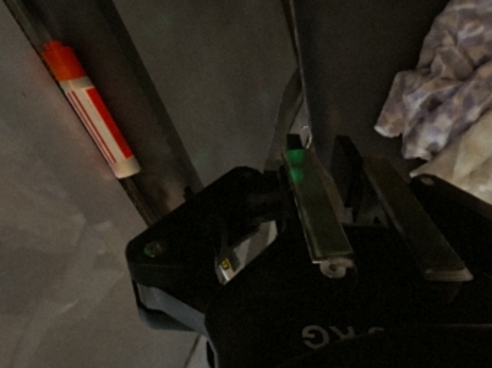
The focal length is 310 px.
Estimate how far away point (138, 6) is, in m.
0.372
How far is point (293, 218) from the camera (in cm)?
9.3
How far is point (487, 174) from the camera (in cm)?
34.7
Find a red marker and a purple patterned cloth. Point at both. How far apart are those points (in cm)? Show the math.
Red marker: at (94, 114), depth ≈ 27.5 cm
Purple patterned cloth: at (473, 71), depth ≈ 30.0 cm
Difference in the image plane ≈ 35.3 cm
Depth difference = 30.0 - 27.5 = 2.5 cm
Total distance = √(difference in the image plane² + depth difference²) = √(35.3² + 2.5²) = 35.4 cm
